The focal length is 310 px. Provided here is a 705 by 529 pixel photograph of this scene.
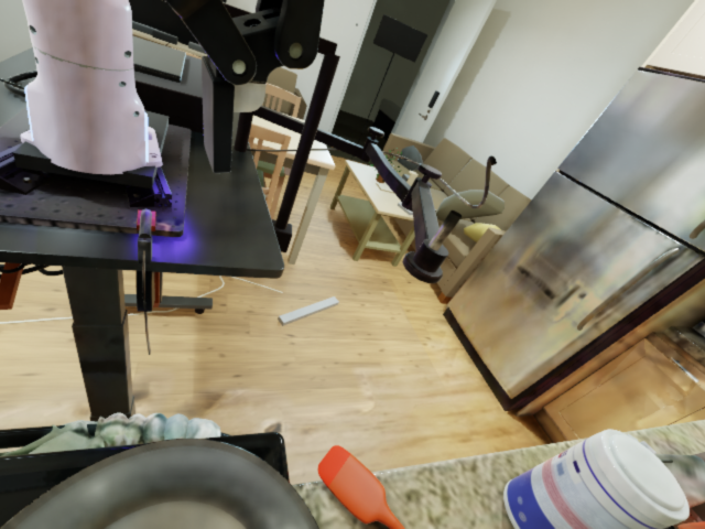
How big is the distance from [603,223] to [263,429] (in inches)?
70.92

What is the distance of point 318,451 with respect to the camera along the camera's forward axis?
1317mm

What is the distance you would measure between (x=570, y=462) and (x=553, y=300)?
146.0cm

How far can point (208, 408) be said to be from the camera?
1.259 metres

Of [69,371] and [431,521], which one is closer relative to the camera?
[431,521]

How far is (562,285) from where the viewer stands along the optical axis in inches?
67.61

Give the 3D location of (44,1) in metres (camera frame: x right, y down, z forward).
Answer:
(-0.346, -0.293, 0.321)

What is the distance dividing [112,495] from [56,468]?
0.073 m

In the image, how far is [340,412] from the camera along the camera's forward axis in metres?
1.494

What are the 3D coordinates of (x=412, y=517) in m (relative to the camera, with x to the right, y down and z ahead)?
(0.085, 0.378, 0.479)

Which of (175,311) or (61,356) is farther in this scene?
(175,311)

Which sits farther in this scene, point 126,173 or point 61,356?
point 61,356

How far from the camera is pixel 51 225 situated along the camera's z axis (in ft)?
1.292

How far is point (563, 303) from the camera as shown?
1706 mm

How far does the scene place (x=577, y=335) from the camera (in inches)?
64.79

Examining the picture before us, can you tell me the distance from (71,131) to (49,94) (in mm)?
47

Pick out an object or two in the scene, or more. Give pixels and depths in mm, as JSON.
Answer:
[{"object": "red utensil", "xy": [359, 489], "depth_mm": 466}]

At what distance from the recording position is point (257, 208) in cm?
61.9
